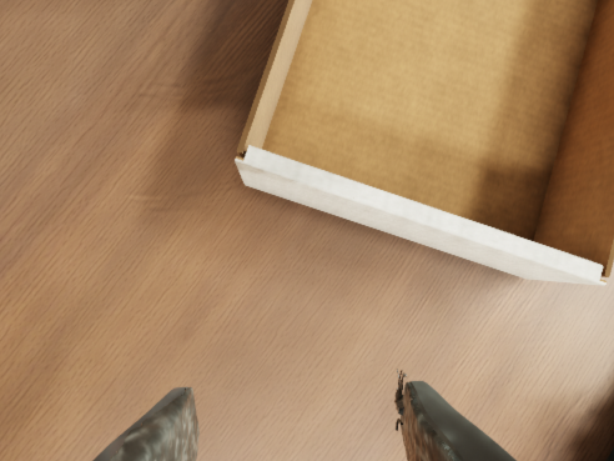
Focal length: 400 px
1. Estimate how far from the lens the spot at column 286, row 355 is. Give it in cm. Round it.
Roughly 22 centimeters.
2. i need the depth for the spot at column 84, row 274
Give it in cm. Round it.
Roughly 22 centimeters.
3. the depth at the spot at column 64, row 161? Give it in cm. Round it.
Roughly 22 centimeters.
4. depth of the spot at column 87, row 245
Give it in cm. Round it.
Roughly 22 centimeters.
5. What's the range from the camera to the spot at column 131, row 282? Give it in cm. Round it.
Roughly 22 centimeters.
